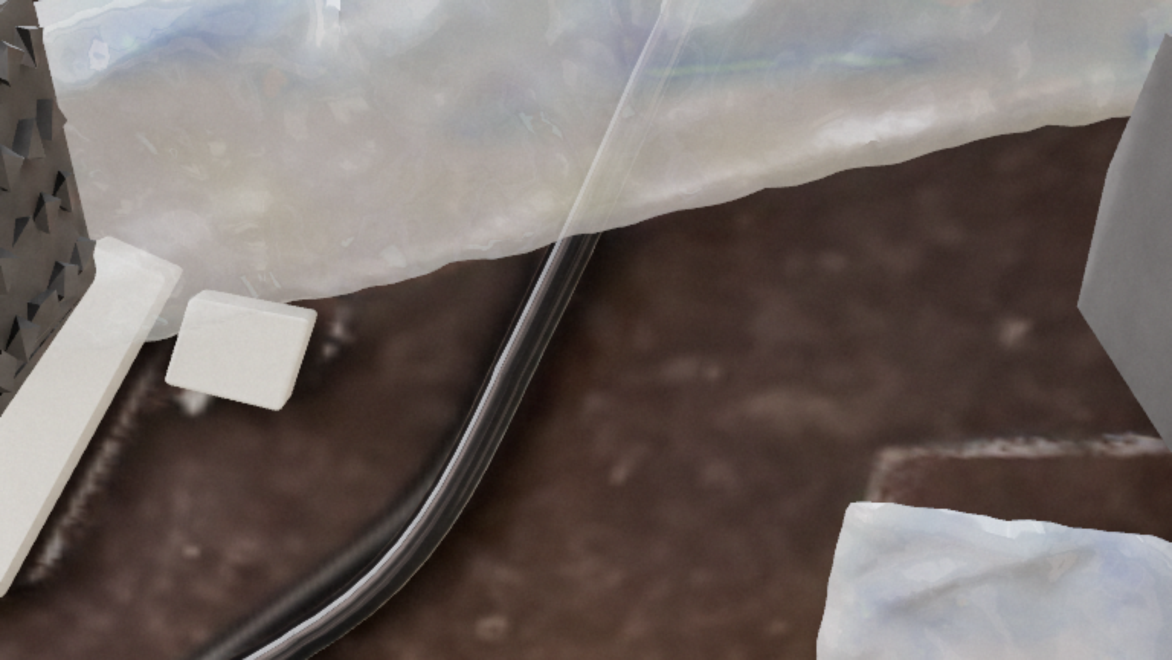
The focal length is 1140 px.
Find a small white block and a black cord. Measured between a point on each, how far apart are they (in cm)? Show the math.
Small white block: at (266, 349), depth: about 17.5 cm
Black cord: at (374, 585), depth: about 18.5 cm
Offset across the image: about 4.1 cm
Depth offset = 18.5 - 17.5 = 1.0 cm
Straight-line distance = sqrt(offset across the image^2 + depth offset^2) = sqrt(4.1^2 + 1.0^2) = 4.2 cm
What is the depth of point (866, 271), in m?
0.182
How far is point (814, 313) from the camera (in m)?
0.183
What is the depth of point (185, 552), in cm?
19.1
